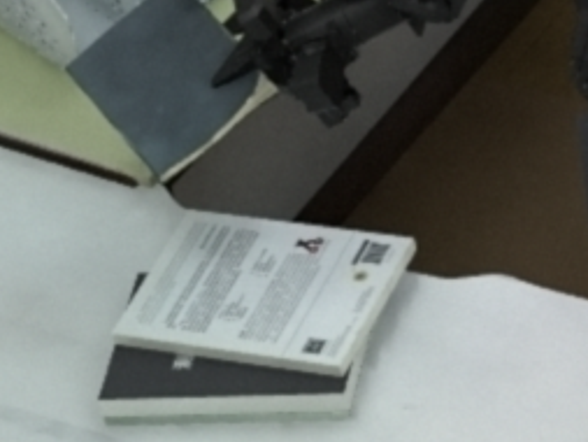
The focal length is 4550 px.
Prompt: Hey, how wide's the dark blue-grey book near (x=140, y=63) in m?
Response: 0.15

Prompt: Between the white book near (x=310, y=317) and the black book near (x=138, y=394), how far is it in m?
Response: 0.19

